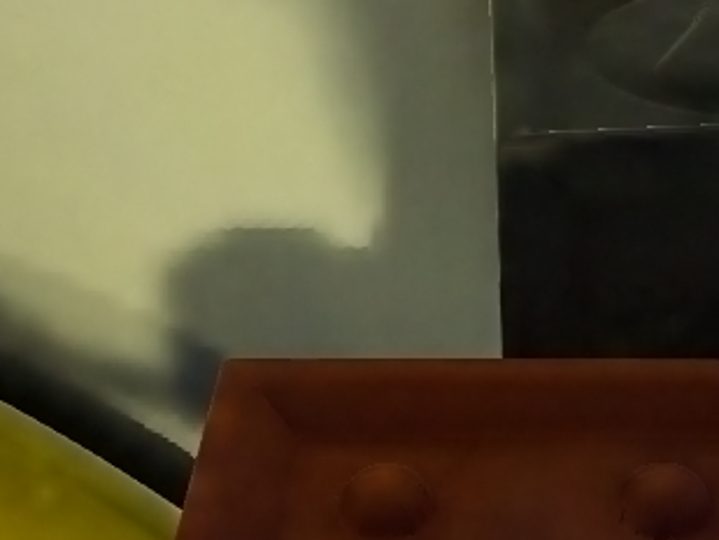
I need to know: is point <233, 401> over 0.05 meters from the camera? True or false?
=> true
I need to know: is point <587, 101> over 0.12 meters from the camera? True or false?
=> true
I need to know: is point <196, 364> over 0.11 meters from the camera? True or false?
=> true
